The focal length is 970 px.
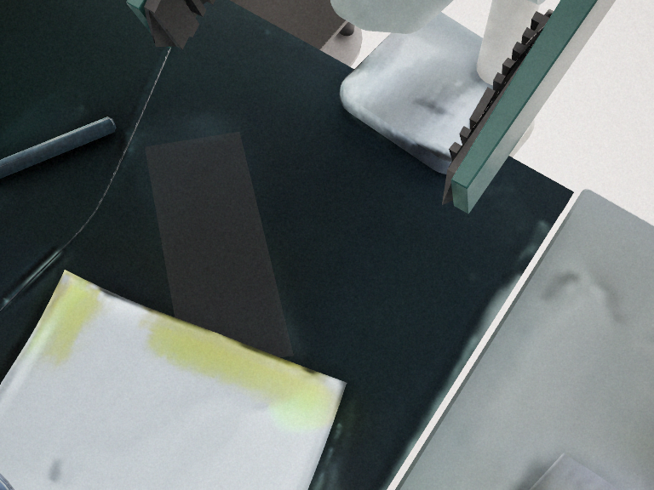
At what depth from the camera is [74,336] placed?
46.6 cm

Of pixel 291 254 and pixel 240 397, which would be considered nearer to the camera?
pixel 240 397

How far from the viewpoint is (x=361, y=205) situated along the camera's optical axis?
1.703 ft

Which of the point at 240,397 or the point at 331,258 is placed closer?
the point at 240,397

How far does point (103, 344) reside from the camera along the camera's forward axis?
1.527ft

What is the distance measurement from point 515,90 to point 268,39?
1.217ft

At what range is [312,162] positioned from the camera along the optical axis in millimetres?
529

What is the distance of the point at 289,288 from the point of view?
19.36 inches

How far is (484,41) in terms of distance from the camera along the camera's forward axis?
0.52 m

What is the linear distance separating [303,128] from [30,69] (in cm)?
15.6

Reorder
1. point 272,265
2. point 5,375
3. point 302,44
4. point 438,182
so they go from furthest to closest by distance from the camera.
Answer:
point 302,44 → point 438,182 → point 272,265 → point 5,375

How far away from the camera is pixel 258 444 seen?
44.9 centimetres

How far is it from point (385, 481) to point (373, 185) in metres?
0.16

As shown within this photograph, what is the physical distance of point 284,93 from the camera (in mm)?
550

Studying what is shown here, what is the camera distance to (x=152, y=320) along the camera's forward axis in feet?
1.55

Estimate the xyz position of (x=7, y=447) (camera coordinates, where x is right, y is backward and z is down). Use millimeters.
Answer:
(-144, -438, 91)

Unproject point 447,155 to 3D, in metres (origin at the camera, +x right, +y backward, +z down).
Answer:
(0.065, -0.523, -0.048)

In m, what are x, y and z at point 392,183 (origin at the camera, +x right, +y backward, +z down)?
(0.036, -0.528, -0.034)

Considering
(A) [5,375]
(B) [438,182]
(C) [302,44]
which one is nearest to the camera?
(A) [5,375]

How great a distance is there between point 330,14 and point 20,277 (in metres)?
0.66

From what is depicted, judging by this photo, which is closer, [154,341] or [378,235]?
[154,341]

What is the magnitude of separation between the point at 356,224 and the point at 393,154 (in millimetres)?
50

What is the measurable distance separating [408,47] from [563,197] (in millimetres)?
123
